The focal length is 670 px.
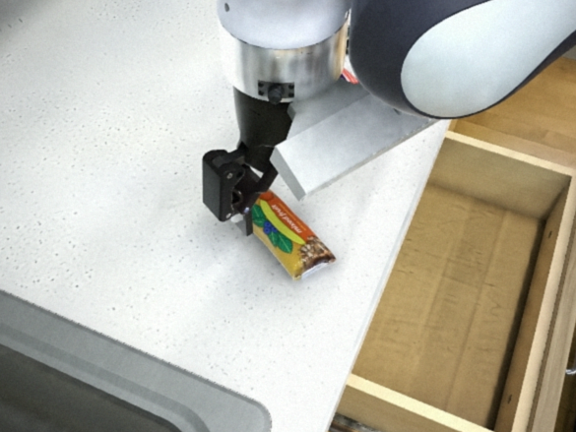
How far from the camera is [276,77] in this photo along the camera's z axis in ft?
1.437

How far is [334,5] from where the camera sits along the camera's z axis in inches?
16.37

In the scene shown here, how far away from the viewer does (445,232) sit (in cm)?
85.7

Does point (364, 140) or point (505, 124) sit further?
point (505, 124)

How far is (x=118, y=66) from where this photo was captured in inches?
31.72

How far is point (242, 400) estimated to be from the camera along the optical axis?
557 mm

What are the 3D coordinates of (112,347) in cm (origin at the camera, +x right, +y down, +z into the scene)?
(-15.3, 11.5, 58.2)

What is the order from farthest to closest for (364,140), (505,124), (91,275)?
(505,124)
(91,275)
(364,140)

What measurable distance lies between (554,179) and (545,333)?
0.729ft

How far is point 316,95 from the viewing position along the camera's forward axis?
46.2 centimetres

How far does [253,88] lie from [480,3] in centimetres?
18.5

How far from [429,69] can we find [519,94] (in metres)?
1.843

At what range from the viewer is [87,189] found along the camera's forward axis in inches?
27.26

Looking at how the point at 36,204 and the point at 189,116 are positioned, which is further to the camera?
the point at 189,116

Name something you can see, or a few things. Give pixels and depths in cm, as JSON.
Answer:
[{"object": "mixed fruit snack bar", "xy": [288, 236], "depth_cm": 63.1}]

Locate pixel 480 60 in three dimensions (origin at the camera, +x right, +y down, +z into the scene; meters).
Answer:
(0.091, -0.073, 0.318)

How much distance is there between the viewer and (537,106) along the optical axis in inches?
78.74

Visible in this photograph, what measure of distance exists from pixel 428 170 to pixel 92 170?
35.9 cm
